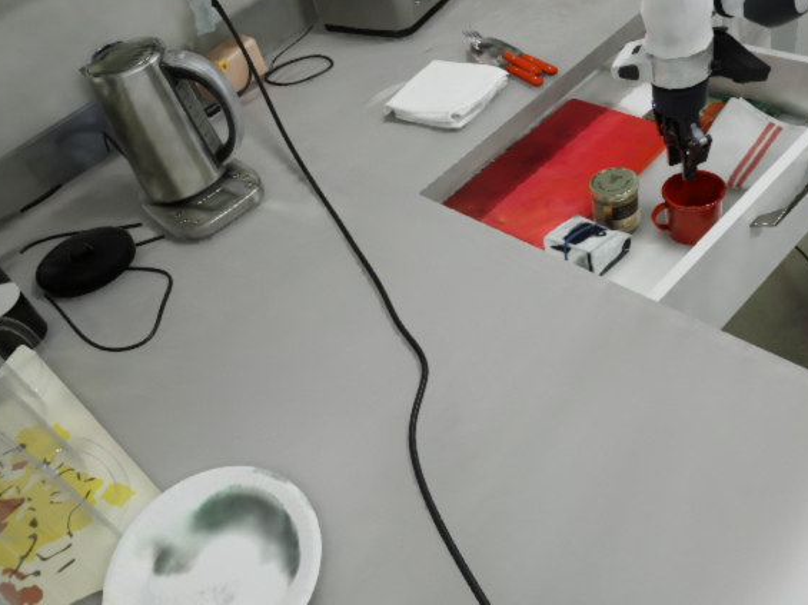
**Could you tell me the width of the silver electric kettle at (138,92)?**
199 mm

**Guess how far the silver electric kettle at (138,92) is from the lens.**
1162 mm

